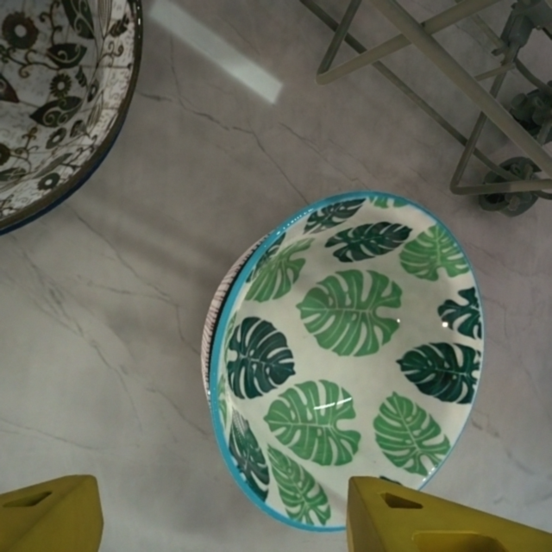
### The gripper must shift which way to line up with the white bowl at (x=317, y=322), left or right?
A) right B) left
A)

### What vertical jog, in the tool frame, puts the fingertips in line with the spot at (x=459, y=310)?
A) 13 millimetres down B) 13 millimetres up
A)

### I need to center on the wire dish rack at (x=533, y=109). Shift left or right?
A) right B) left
A)

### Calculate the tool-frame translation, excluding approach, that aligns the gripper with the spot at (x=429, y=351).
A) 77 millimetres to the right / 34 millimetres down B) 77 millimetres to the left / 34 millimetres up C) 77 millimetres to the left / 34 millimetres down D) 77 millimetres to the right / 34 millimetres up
A)

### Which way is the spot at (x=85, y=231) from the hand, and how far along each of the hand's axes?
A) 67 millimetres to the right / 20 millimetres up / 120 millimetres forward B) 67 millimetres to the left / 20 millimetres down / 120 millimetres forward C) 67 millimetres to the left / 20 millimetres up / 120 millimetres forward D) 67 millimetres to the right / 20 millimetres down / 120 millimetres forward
C)

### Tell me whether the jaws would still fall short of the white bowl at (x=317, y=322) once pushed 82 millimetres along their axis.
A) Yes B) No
A)

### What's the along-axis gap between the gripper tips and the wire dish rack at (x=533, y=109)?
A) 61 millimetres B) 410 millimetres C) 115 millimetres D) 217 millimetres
D)

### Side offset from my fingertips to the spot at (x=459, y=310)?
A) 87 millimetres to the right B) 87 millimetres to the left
A)

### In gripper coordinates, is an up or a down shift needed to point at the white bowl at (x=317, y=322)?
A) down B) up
A)

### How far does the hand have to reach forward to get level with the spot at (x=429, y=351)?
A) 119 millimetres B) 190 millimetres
A)

